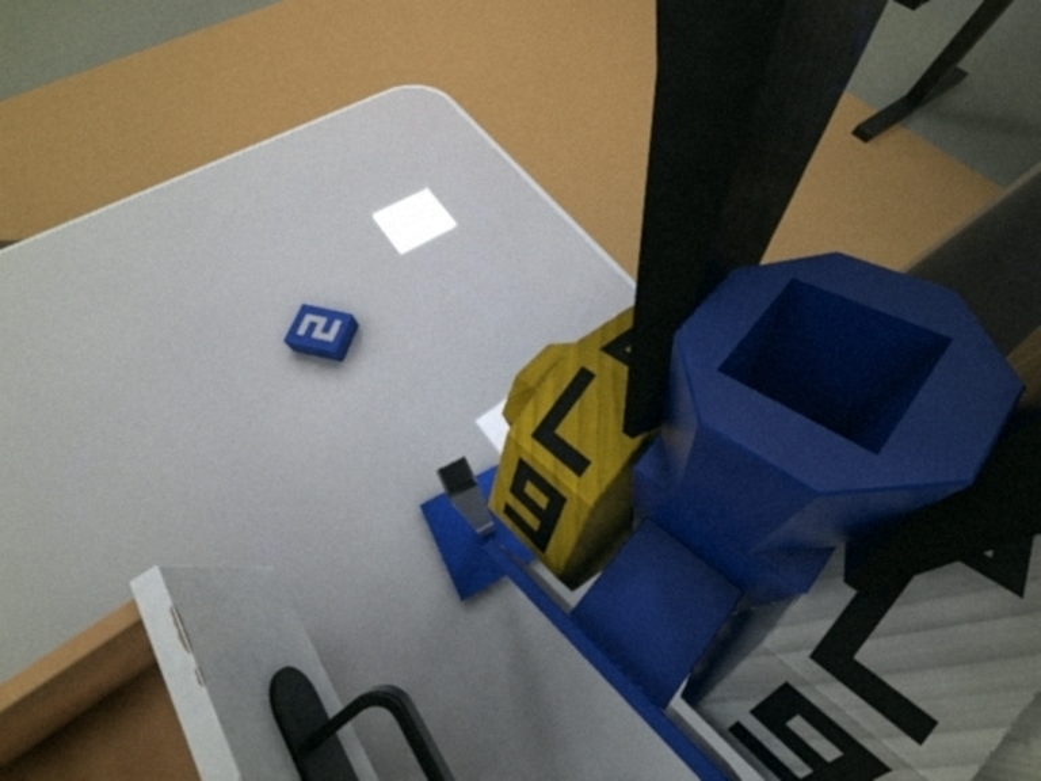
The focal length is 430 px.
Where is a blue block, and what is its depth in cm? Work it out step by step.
Location: (319, 327)
Opposite edges: (316, 356), (326, 309)
Size in the image = sqrt((326 - 316)^2 + (356 - 309)^2) = 48 px
True size: about 4.3 cm
Depth = focal length * true size / size in the image = 430 * 4.3 / 48 = 38.5 cm
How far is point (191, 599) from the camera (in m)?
0.150
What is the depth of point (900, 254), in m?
1.406
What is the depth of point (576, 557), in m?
0.077
